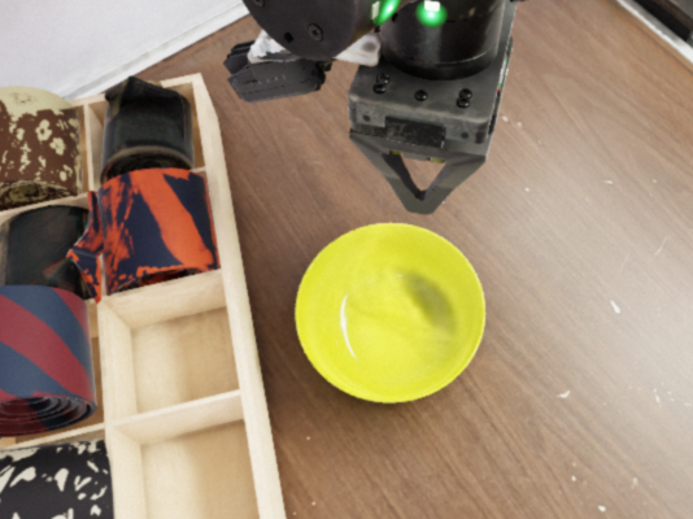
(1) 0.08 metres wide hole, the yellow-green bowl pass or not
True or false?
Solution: False
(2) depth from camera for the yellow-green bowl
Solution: 0.474 metres.
